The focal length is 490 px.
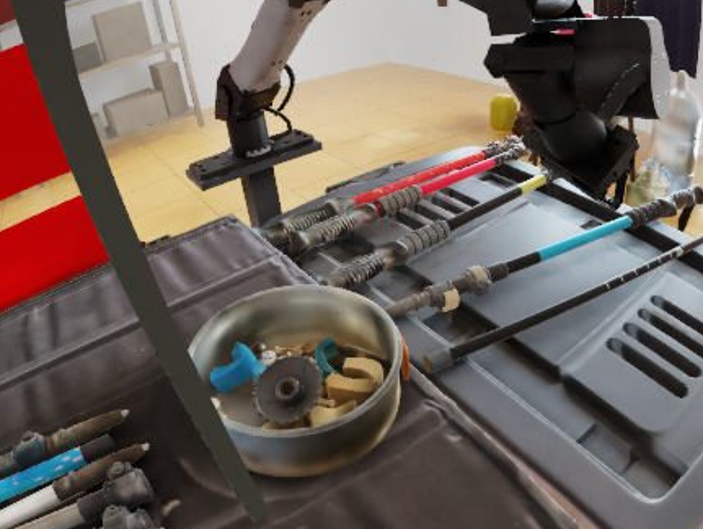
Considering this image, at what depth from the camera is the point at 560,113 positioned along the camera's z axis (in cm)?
35.1

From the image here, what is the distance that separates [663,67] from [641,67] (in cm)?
3.4

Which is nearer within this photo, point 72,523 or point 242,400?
point 72,523

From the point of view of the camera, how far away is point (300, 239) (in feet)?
2.051

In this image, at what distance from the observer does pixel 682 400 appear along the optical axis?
403mm

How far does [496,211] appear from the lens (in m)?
0.726

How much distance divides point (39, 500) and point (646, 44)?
1.670 feet

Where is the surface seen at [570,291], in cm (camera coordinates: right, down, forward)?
(26.7, 2.8, 56.1)

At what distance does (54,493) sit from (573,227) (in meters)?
0.705

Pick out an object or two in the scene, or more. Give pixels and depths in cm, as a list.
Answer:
- red hiking pole [408,195]: 71.2 cm

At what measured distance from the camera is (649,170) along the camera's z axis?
4.794ft

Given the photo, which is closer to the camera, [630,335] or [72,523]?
[72,523]

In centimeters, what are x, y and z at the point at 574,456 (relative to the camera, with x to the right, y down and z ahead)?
(19.0, 15.3, 36.2)

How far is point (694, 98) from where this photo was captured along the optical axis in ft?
4.687

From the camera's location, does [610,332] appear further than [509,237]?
No

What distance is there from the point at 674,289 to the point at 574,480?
0.338 metres

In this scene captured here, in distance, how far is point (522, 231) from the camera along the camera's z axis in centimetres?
68.1

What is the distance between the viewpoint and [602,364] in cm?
45.6
